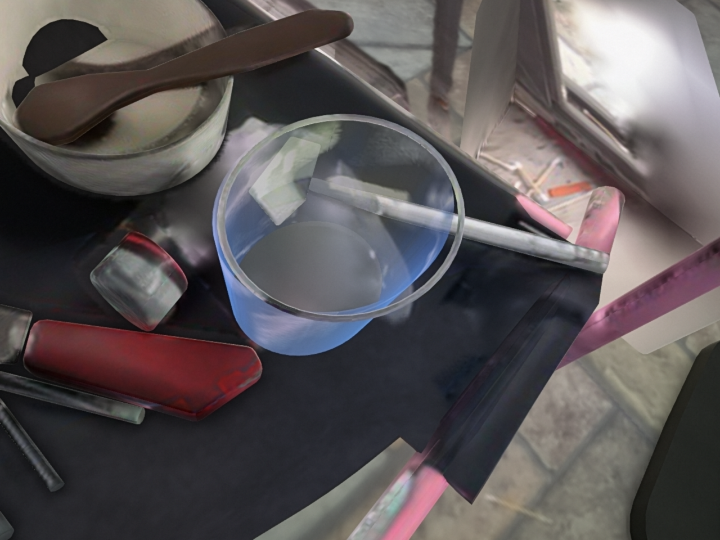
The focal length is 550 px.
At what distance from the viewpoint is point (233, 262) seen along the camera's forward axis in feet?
0.60

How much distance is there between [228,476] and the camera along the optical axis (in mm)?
229

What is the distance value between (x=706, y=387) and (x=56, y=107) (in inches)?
26.50

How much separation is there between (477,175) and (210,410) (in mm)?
191

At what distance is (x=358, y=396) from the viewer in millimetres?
253

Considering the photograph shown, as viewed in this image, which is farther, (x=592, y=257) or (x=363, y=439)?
(x=592, y=257)

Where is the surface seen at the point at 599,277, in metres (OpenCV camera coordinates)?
(0.121, 0.004, 0.278)

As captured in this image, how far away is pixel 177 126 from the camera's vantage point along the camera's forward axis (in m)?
0.30

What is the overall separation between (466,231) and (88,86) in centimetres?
19.8

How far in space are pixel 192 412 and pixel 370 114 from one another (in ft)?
0.63

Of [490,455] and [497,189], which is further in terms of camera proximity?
[497,189]

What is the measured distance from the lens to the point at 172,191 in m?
0.28

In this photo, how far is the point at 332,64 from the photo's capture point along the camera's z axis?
1.070 ft

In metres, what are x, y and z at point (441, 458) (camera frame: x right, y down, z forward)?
(0.034, 0.078, 0.226)

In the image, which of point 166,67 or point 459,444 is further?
point 166,67

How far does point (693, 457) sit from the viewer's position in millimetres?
575

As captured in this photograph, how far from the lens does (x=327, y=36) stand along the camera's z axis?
0.862 feet

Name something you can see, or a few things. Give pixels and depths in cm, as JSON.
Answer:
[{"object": "brown spoon", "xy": [61, 100], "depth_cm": 25.9}, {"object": "clear cup", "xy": [319, 211], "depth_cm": 27.9}, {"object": "thin dark grey rod", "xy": [19, 436], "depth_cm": 21.3}, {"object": "long thin grey rod", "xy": [475, 229], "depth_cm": 28.1}]
